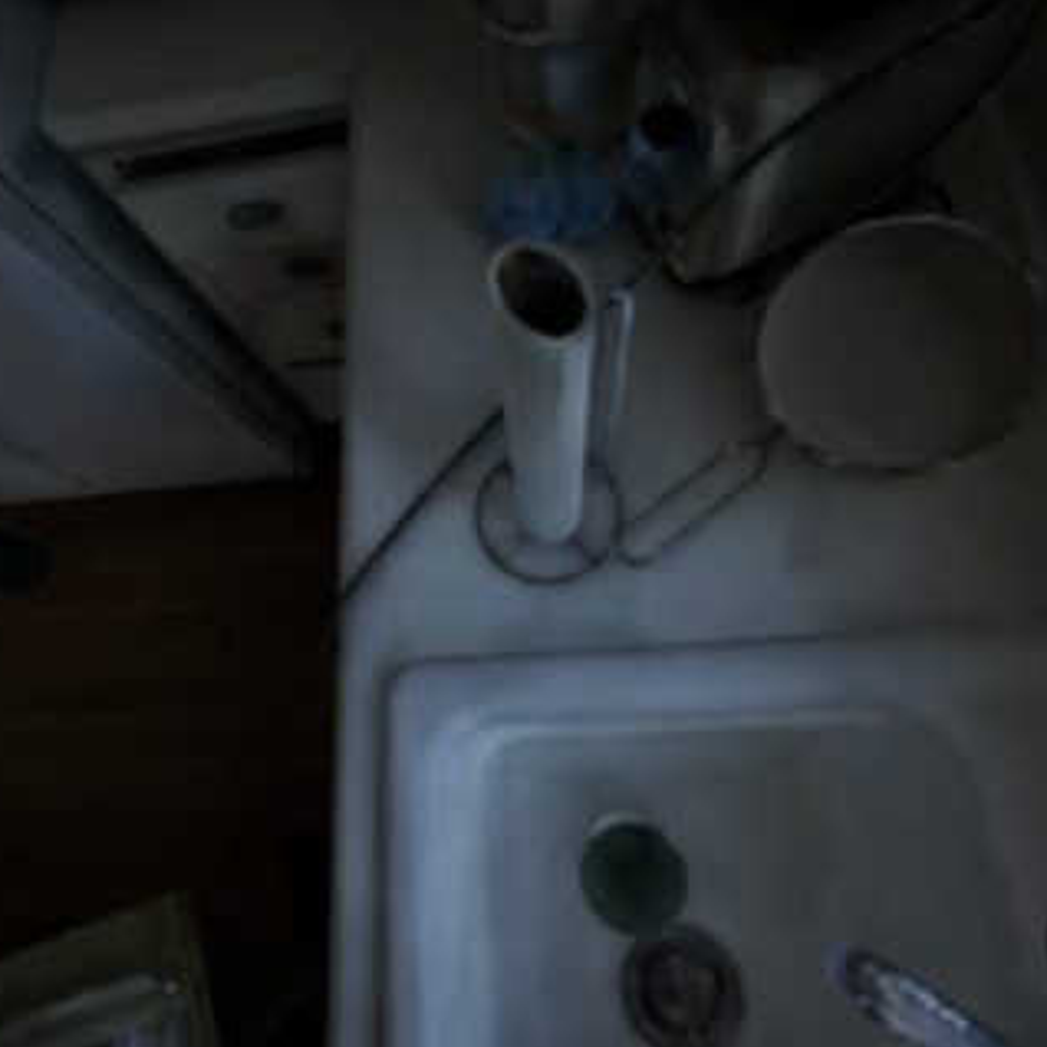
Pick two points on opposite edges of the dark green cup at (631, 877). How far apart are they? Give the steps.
Real size ≈ 9.8 cm
Endpoints: (594, 915), (669, 839)
Size in pixels = sqrt((669 - 594)^2 + (915 - 839)^2) = 107 px
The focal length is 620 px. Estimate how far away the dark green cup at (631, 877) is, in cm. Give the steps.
Distance = focal length * real size / size in pixels = 620 * 9.8 / 107 = 56.8 cm
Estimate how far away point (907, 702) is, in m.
0.442
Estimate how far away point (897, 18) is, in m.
0.390
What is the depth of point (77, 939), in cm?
58.1
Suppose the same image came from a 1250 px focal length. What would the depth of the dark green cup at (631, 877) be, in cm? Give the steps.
Distance = focal length * real size / size in pixels = 1250 * 9.8 / 107 = 114.5 cm
